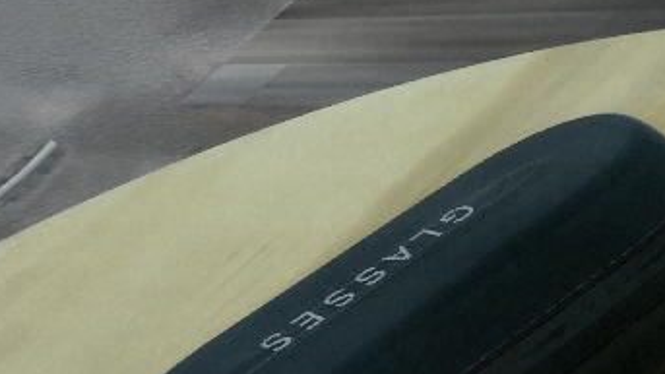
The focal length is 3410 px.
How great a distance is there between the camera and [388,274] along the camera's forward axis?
2.429ft

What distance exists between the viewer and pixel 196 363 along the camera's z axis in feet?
2.444

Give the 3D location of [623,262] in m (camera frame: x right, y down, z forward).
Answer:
(0.062, 0.016, 0.730)

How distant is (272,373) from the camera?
725 mm

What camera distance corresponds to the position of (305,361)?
723mm

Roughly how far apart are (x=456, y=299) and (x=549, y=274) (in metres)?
0.021

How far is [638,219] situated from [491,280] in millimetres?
36

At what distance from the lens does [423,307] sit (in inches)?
28.36

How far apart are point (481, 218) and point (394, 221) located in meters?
0.030

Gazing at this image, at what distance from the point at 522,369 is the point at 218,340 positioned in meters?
0.072

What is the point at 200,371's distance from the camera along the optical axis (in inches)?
29.15

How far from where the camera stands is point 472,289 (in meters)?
0.722

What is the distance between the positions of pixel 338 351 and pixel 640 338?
0.227 feet

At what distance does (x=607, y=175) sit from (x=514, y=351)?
4.5 centimetres

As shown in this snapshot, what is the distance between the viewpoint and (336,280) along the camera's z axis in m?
0.751

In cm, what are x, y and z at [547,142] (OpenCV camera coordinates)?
(4.8, -1.0, 76.4)

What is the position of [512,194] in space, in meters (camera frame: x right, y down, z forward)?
(0.039, 0.002, 0.746)

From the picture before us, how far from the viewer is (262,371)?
727 mm
